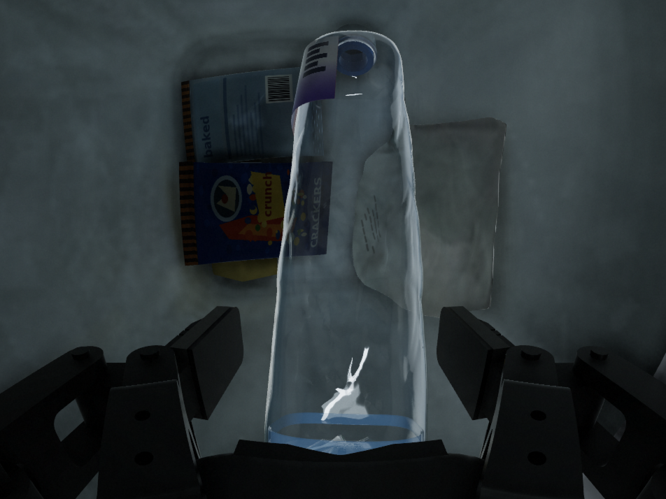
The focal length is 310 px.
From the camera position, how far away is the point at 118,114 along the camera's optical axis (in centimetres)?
11.5

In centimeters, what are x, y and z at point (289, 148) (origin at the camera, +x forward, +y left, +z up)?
(20.4, 3.0, 6.9)

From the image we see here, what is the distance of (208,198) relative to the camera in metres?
0.187

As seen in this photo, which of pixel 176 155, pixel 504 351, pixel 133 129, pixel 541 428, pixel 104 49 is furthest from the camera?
pixel 176 155

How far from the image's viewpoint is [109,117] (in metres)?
0.107

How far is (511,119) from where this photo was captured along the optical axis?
0.095 m

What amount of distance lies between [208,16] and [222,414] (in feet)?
0.722

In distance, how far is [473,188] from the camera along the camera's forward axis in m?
0.123

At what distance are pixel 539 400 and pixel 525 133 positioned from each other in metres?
0.091

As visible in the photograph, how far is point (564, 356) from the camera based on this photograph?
7.6 cm

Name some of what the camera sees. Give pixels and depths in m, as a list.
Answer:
- clear plastic bottle (349, 123): 0.124 m

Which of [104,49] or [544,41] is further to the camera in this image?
[104,49]

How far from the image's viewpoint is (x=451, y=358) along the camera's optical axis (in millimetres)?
89

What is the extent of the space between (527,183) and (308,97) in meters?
0.097

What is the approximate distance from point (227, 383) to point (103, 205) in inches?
3.68

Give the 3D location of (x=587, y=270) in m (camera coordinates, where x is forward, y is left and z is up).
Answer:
(0.068, -0.074, -0.006)

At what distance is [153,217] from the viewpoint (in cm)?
16.0

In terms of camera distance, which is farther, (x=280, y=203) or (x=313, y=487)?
(x=280, y=203)
